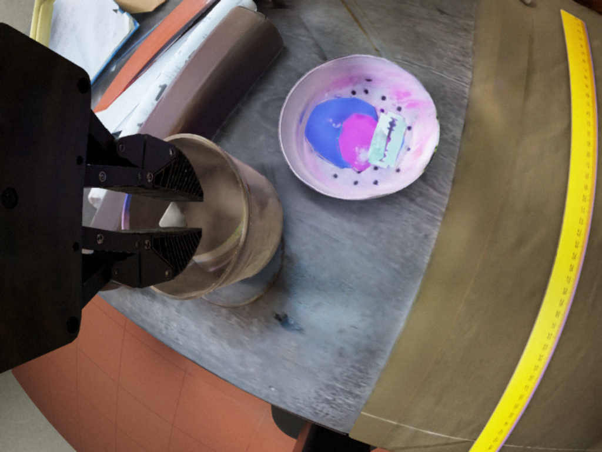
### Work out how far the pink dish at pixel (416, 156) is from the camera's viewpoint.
Around 19.4 centimeters.

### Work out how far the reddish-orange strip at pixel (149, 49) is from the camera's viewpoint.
Around 25.1 centimeters.

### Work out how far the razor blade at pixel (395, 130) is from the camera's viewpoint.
Around 20.5 centimeters.

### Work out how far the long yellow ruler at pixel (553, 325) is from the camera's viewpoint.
Around 17.4 centimeters.

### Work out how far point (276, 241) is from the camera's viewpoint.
Around 21.9 centimeters.

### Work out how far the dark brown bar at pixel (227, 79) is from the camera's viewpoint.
Around 20.7 centimeters.

